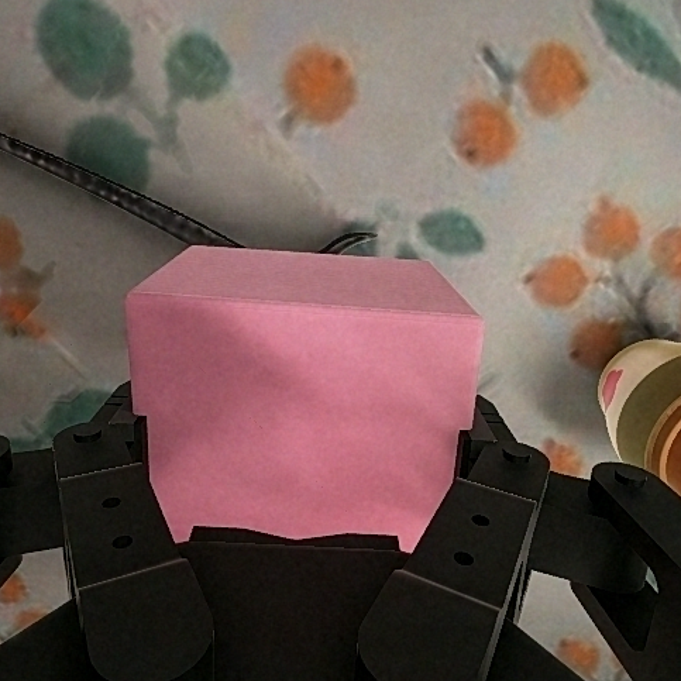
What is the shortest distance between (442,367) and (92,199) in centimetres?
15.9

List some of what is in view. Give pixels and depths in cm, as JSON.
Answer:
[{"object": "black spoon", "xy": [144, 210], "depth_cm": 20.1}]

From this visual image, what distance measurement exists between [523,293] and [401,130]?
7.9cm

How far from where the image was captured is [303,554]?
0.275 feet

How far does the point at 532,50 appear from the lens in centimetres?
20.0

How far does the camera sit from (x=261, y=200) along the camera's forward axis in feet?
0.70

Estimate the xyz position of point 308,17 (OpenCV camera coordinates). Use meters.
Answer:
(-0.011, -0.111, 0.193)

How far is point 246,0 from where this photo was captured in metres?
0.19

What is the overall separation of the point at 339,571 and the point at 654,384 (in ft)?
0.52

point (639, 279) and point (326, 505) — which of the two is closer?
point (326, 505)

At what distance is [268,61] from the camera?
0.20 meters

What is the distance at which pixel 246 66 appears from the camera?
0.20 meters

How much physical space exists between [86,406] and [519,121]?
0.668 feet

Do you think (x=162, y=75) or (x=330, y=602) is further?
(x=162, y=75)

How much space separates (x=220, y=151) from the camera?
20.8cm

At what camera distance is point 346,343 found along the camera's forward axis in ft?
0.38

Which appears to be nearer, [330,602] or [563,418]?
[330,602]

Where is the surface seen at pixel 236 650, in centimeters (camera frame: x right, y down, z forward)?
(-1.2, 3.5, 6.8)
